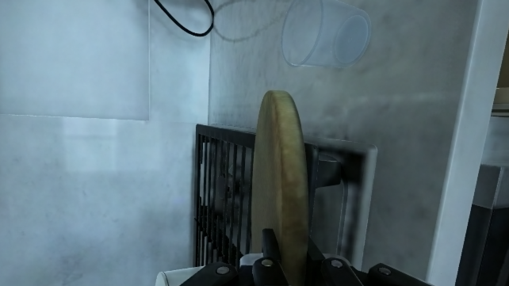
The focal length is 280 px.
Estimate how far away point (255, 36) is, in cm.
50.1
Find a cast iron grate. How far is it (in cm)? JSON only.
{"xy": [227, 134], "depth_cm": 50.9}
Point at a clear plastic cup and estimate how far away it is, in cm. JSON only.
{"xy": [335, 43], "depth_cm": 26.2}
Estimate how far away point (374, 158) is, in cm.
27.3
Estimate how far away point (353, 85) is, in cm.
29.8
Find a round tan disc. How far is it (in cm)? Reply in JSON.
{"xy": [274, 135], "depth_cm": 16.6}
